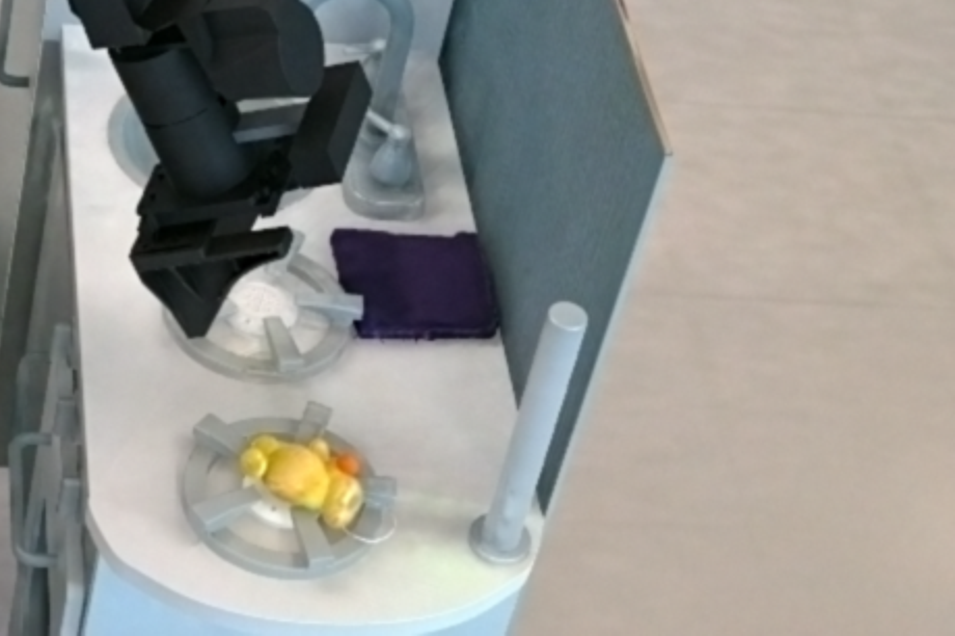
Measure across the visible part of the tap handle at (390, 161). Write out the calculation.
Physical size ≈ 5.2 cm
Edges: (387, 120), (393, 189)
Size in pixels = √((393 − 387)² + (189 − 120)²) = 69 px
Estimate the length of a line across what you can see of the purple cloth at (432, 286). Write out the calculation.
Physical size ≈ 10.7 cm
Edges: (342, 286), (491, 286)
Size in pixels = 491 − 342 = 149 px
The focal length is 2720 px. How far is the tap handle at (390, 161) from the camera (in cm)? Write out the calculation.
Distance = focal length × physical size ÷ size in pixels = 2720 × 5.2 ÷ 69 = 205.0 cm
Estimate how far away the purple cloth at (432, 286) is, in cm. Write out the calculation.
Distance = focal length × physical size ÷ size in pixels = 2720 × 10.7 ÷ 149 = 195.3 cm
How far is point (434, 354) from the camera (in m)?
1.89
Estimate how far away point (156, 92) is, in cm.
160.4
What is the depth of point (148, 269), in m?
1.65
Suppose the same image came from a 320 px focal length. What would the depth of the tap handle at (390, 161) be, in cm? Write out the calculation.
Distance = focal length × physical size ÷ size in pixels = 320 × 5.2 ÷ 69 = 24.1 cm
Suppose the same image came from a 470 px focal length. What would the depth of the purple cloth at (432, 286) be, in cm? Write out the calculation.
Distance = focal length × physical size ÷ size in pixels = 470 × 10.7 ÷ 149 = 33.8 cm
